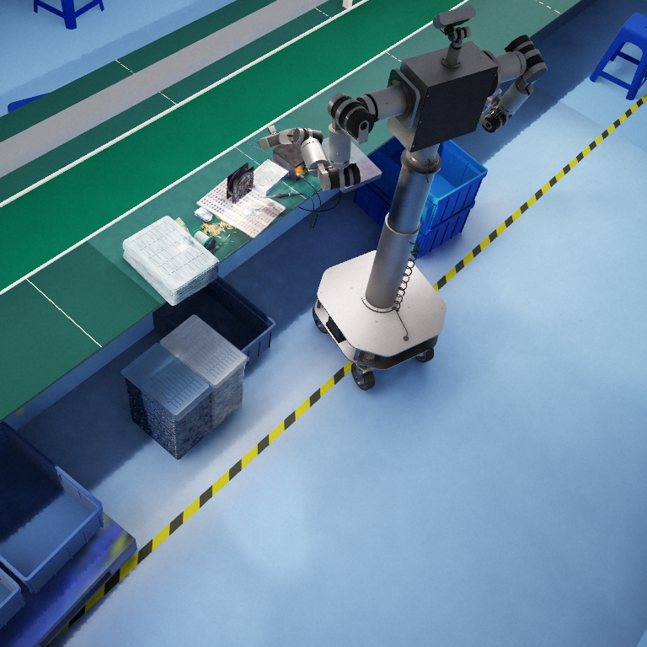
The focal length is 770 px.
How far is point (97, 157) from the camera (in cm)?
361.9
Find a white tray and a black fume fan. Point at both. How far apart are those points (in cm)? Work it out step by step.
White tray: pixel (283, 173), depth: about 369.3 cm
Black fume fan: pixel (244, 177), depth: about 346.3 cm
Offset in the image plane: about 17.4 cm
Depth offset = 369.3 - 346.3 = 23.0 cm
Distance = sqrt(offset in the image plane^2 + depth offset^2) = sqrt(17.4^2 + 23.0^2) = 28.8 cm
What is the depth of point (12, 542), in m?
3.177
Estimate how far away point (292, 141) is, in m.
3.073
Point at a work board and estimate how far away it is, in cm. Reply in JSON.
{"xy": [266, 214], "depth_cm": 352.3}
